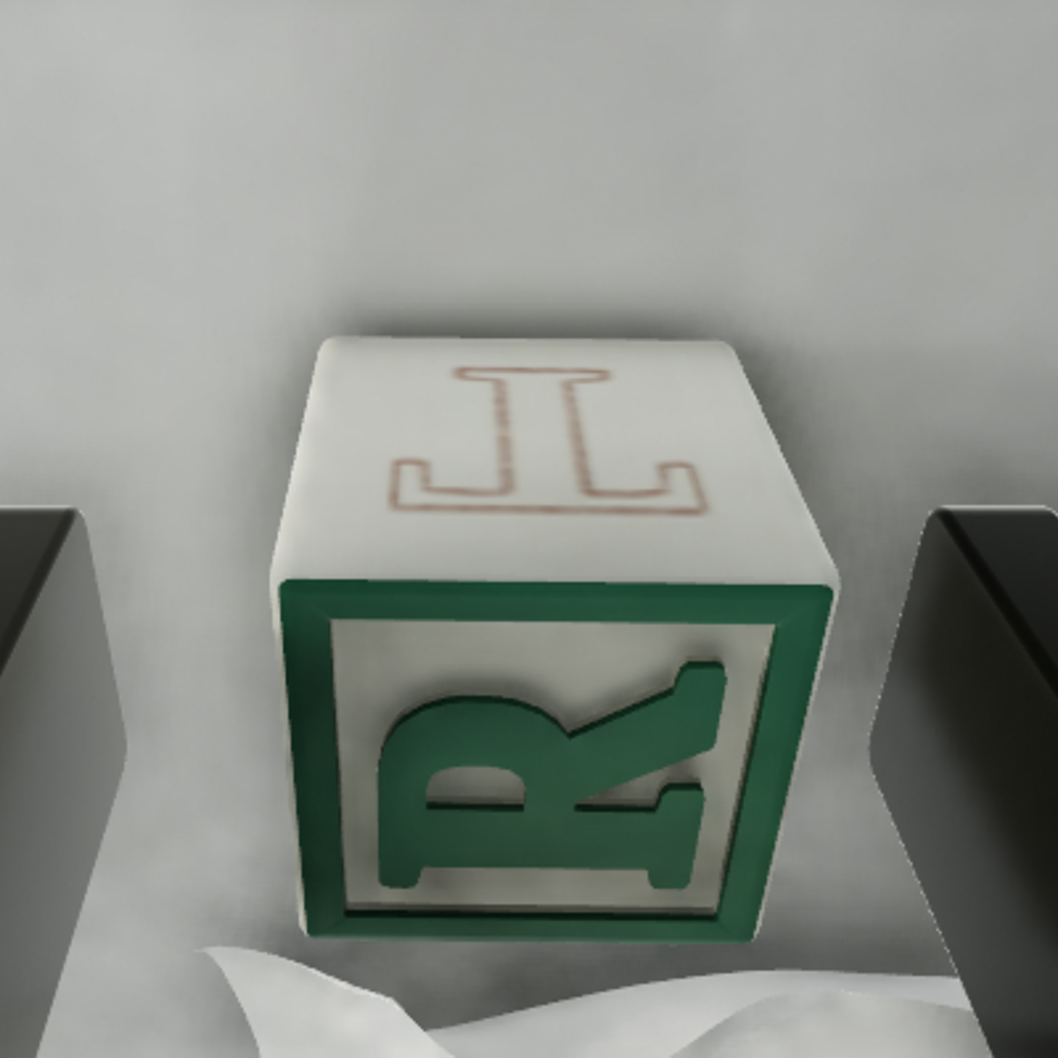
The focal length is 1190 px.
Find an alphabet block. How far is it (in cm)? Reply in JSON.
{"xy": [538, 747], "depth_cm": 6.8}
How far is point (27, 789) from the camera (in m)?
0.064
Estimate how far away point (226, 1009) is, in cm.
13.2
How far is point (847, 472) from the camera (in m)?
0.093
